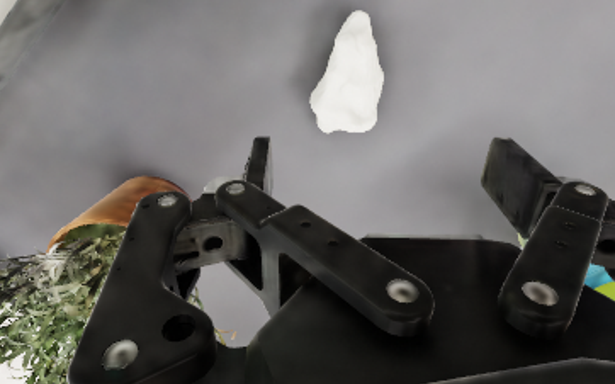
<question>How far apart are the potted plant seen at (101,233) and the spot at (581,87) in real space, point to point? In mm, please.</question>
<answer>314 mm</answer>
<question>How far apart are the spot at (99,146) and the spot at (544,316) in real space, point to point? In mm, please.</question>
<answer>287 mm</answer>
<question>How far apart are the spot at (213,199) and the spot at (379,84) in real space, point to point? In mm, please.</question>
<answer>153 mm</answer>
<question>How far apart are the spot at (308,325) and the spot at (316,136) in real space, point to point? In mm, please.</question>
<answer>208 mm</answer>
<question>Which sits closer to the camera, the potted plant seen at (101,233) or the spot at (316,136), in this frame?</question>
<answer>the potted plant seen at (101,233)</answer>
<question>How far is the spot at (379,84) from where the picture was taken? In mm, please.</question>
<answer>235 mm</answer>
<question>From the camera, how far is the spot at (544,316)? In mm, please.</question>
<answer>71 mm</answer>
<question>what depth is the spot at (99,146) at
In mm, please.</question>
<answer>278 mm</answer>
